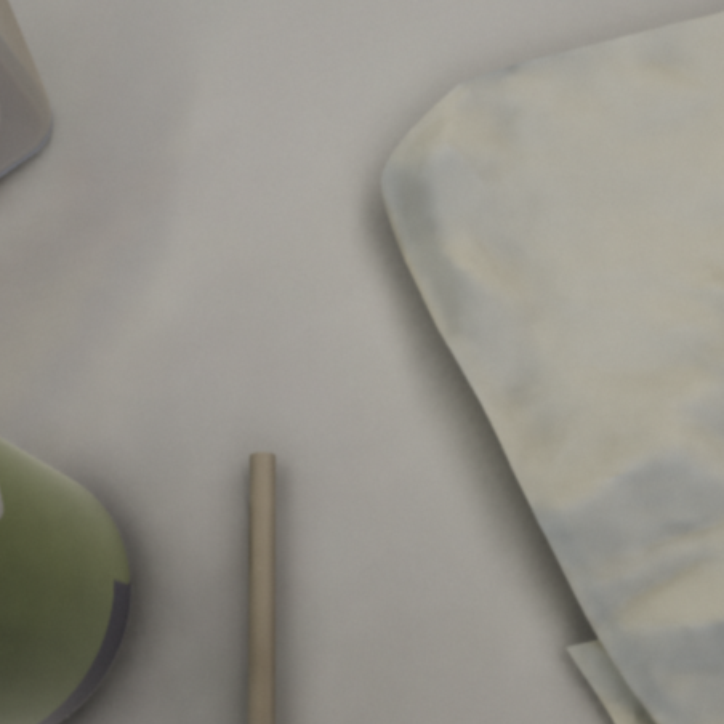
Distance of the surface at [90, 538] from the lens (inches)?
approximately 5.8in
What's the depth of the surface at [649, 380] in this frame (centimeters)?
approximately 15.8cm
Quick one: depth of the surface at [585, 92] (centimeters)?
approximately 17.6cm
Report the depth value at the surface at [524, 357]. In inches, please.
approximately 6.5in
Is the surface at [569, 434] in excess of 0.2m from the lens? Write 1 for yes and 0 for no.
0
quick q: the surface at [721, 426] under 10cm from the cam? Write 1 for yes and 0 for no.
0
